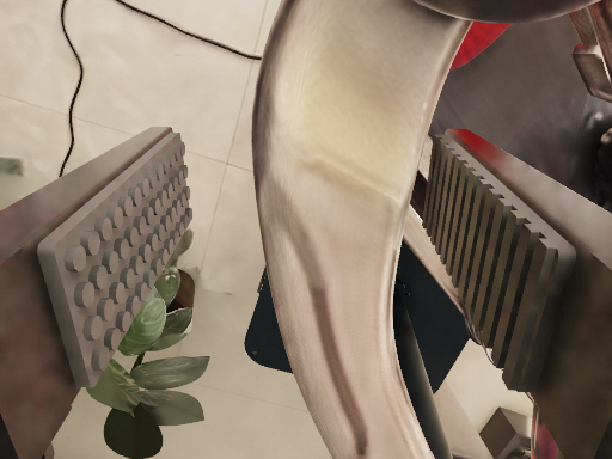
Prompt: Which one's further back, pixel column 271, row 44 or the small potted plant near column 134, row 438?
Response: small potted plant near column 134, row 438

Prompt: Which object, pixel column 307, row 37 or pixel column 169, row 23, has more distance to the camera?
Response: pixel column 169, row 23

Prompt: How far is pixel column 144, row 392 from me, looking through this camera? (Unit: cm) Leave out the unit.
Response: 101.3

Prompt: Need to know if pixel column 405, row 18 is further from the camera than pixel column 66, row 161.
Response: nope

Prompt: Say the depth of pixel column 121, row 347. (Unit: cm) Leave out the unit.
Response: 100.2

